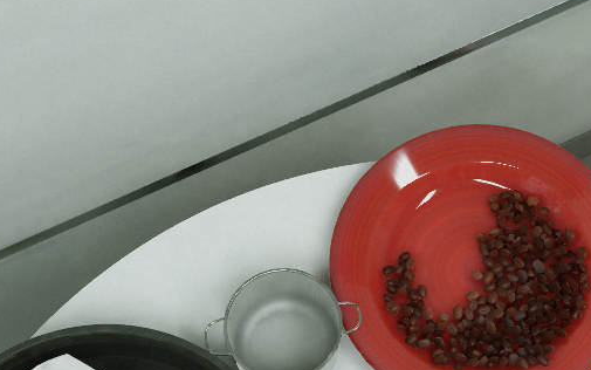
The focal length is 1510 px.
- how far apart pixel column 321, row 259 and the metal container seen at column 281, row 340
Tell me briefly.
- Estimated: 0.08 m.
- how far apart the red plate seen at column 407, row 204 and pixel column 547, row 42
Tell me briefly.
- Estimated: 0.43 m.
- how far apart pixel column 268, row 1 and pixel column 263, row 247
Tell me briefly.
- Estimated: 0.21 m.
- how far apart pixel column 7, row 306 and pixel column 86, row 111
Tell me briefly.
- Estimated: 0.40 m.
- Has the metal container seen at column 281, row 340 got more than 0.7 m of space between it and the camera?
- Yep.
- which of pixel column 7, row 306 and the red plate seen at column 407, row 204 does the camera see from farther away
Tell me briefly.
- Looks like pixel column 7, row 306.
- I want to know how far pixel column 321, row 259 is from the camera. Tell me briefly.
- Roughly 1.30 m from the viewpoint.
